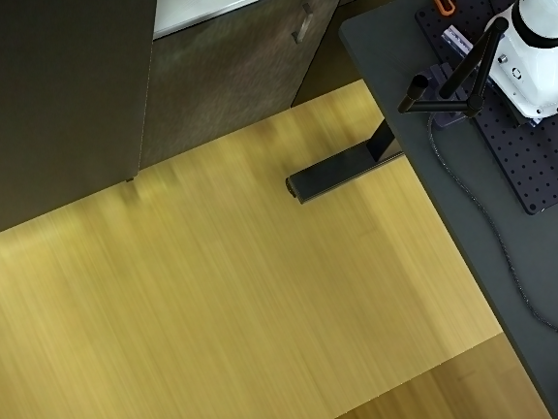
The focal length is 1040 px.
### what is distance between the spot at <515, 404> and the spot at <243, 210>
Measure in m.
0.87

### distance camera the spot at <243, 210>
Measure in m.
2.75

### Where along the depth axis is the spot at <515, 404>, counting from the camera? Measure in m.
2.72

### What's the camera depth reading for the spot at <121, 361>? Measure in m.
2.58

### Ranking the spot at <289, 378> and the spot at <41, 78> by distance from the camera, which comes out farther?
spot at <289, 378>

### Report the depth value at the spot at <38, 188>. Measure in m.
2.36

